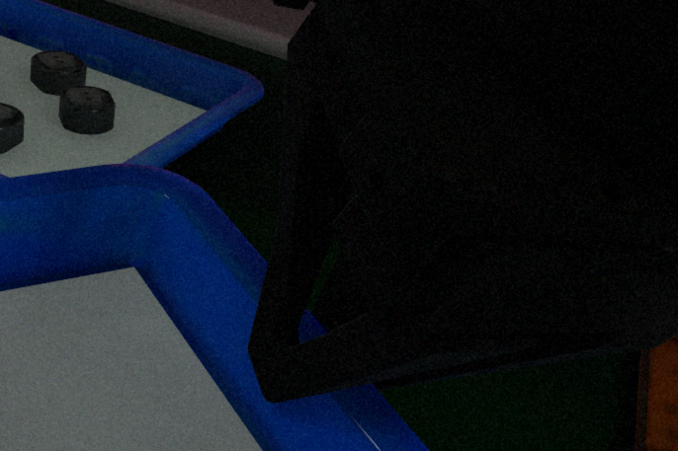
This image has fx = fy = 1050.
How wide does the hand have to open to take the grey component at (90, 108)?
1.0in.

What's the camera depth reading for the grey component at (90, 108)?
19.0in.

